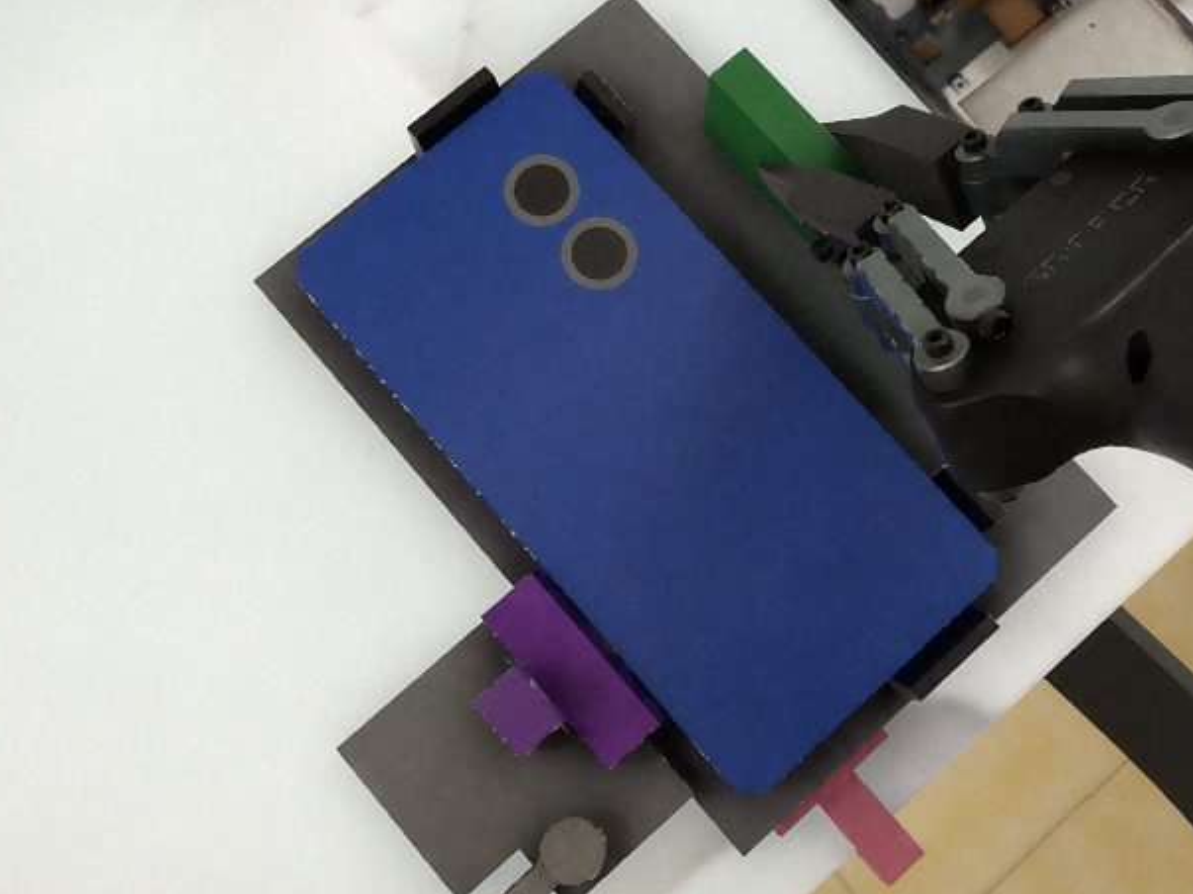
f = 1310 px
In reality, the blue phone cover is three inches wide.
The straight-line distance between the pink t-shaped block @ <879, 831> and the blue phone cover @ <612, 301> is six inches.
The real-world length of the blue phone cover comes to approximately seven inches.
